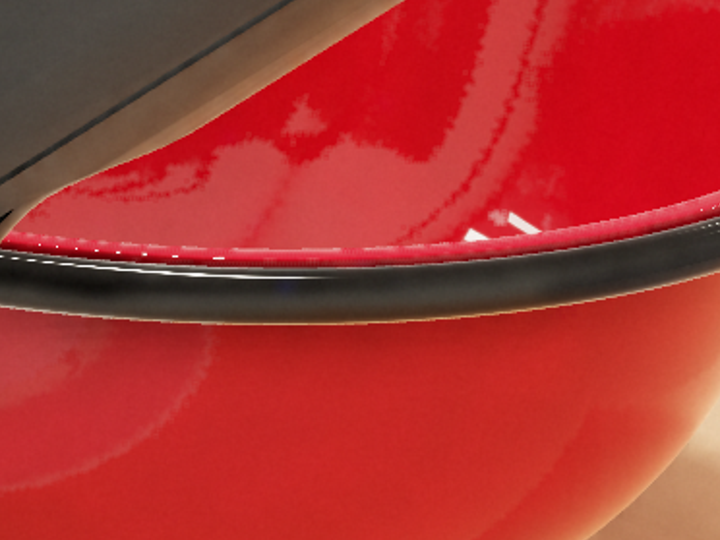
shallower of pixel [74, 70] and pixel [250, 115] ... Pixel [74, 70]
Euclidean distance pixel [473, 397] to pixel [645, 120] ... 10 centimetres
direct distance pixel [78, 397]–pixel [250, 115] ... 13 centimetres
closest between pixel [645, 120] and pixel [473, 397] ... Pixel [473, 397]
